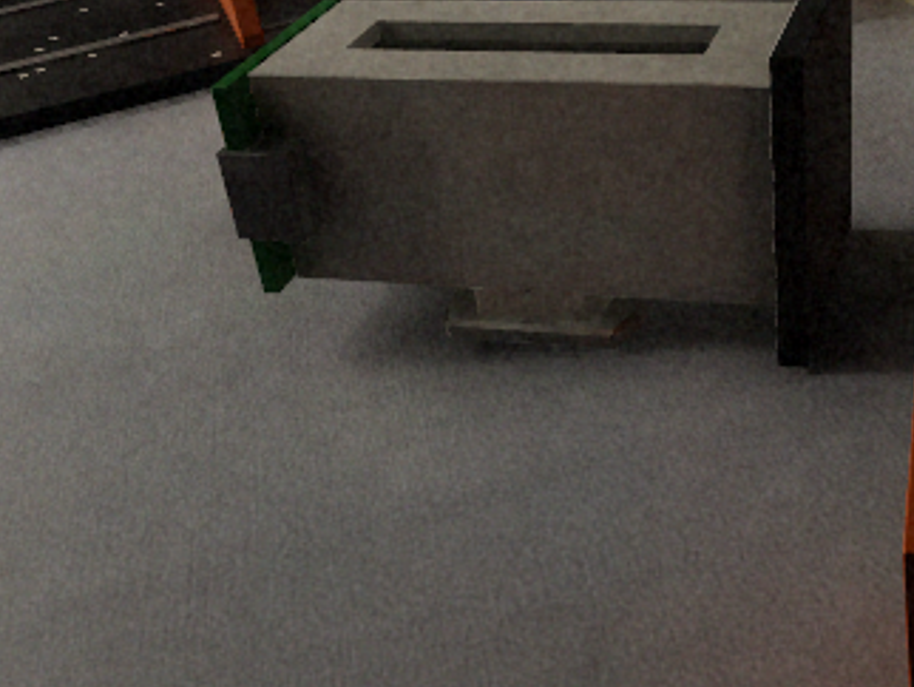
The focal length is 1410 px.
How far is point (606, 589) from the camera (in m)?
0.19
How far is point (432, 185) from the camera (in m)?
0.23
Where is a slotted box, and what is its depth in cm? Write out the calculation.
Location: (401, 166)
Endpoints: (215, 158), (850, 158)
Span in the image = 850 - 215 = 635 px
True span: about 10.5 cm
Depth = focal length * true span / span in the image = 1410 * 10.5 / 635 = 23.3 cm
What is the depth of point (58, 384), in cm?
25.9
